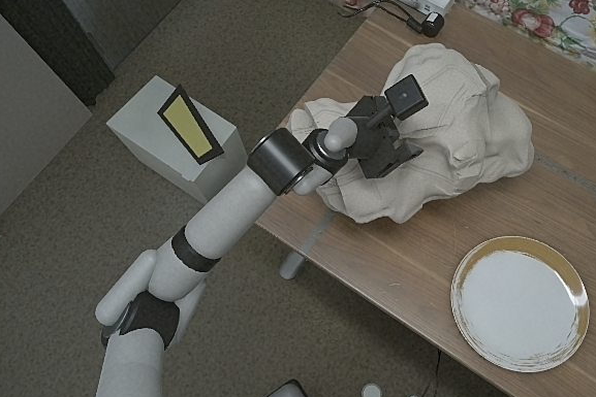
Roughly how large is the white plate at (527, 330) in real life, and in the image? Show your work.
Real span ≈ 26.4 cm
Edges: (451, 304), (588, 304)
Span in the image = 588 - 451 = 137 px
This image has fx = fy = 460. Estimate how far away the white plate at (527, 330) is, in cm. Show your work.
Distance = focal length × real span / span in the image = 460 × 26.4 / 137 = 88.6 cm
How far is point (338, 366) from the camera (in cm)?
171.4
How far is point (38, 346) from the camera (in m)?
1.760
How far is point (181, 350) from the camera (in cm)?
174.5
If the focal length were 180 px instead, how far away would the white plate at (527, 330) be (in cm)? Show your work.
Distance = focal length × real span / span in the image = 180 × 26.4 / 137 = 34.7 cm
